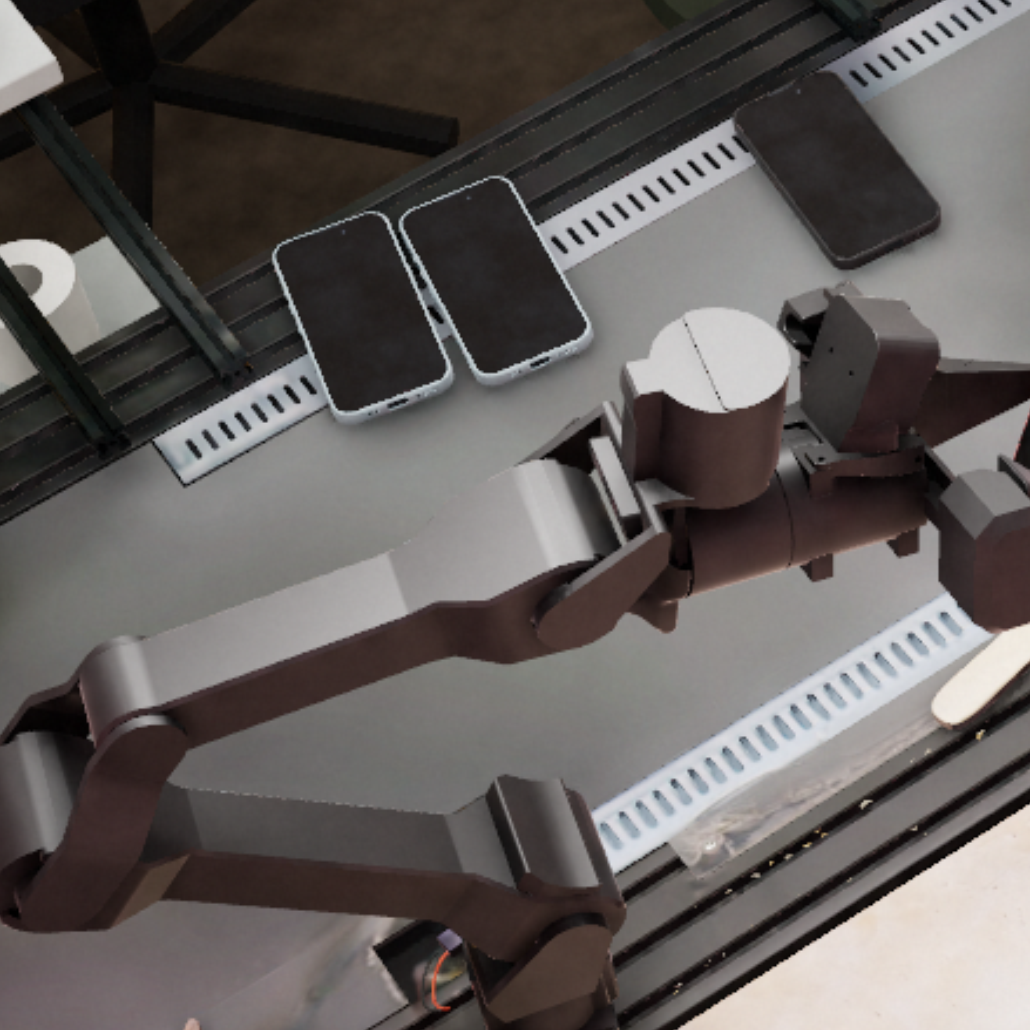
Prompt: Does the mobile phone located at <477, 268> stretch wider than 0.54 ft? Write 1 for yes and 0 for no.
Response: 0

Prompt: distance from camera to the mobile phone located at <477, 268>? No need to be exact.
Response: 6 ft

